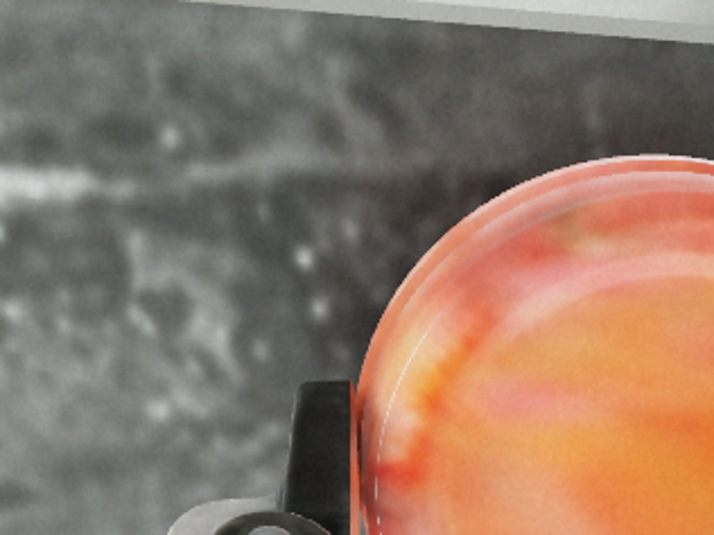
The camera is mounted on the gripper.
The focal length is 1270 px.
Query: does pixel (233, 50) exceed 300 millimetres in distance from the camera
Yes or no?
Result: No
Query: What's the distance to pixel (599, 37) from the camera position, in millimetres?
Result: 176 millimetres
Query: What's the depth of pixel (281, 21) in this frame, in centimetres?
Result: 17.6 centimetres
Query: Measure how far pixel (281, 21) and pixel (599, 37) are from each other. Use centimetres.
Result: 4.4 centimetres
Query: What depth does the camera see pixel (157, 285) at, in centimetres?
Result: 18.7 centimetres
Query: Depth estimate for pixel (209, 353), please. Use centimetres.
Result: 19.0 centimetres
